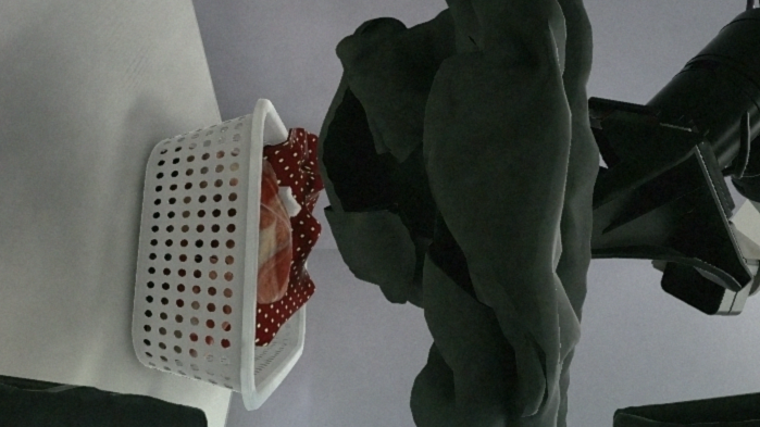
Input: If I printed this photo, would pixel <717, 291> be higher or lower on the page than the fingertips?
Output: higher
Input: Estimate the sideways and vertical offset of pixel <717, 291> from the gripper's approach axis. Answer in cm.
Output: right: 19.2 centimetres, then down: 6.8 centimetres
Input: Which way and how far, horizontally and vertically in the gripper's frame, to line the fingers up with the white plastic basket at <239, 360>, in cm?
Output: left: 12.6 centimetres, then down: 15.6 centimetres
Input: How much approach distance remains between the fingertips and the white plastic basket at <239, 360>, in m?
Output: 0.244 metres
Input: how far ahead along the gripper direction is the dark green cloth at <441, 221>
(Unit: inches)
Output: 2.1 inches
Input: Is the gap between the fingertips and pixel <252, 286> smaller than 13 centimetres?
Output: no
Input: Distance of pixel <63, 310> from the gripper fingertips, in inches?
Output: 11.8 inches
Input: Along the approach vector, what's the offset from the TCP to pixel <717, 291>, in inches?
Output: 7.2 inches
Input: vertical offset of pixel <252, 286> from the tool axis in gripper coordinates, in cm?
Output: down: 10.0 centimetres
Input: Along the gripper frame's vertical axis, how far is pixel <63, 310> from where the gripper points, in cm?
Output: down: 8.5 centimetres
